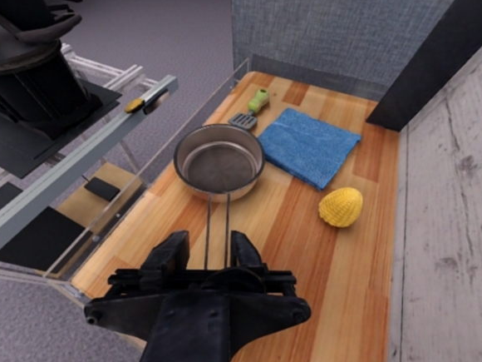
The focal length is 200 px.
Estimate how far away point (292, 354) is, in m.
0.145
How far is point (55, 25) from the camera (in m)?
0.199
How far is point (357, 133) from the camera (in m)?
0.270
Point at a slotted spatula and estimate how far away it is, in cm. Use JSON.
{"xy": [261, 100], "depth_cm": 28.2}
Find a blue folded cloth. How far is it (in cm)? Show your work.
Pixel: (314, 147)
Edge pixels: (270, 124), (342, 164)
Apparent span = √((342 − 270)² + (164 − 124)²) = 82 px
Real span ≈ 10.4 cm
Depth = focal length × real span ÷ apparent span = 200 × 10.4 ÷ 82 = 25.4 cm
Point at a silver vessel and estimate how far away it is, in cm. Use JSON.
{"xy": [215, 176], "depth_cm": 22.9}
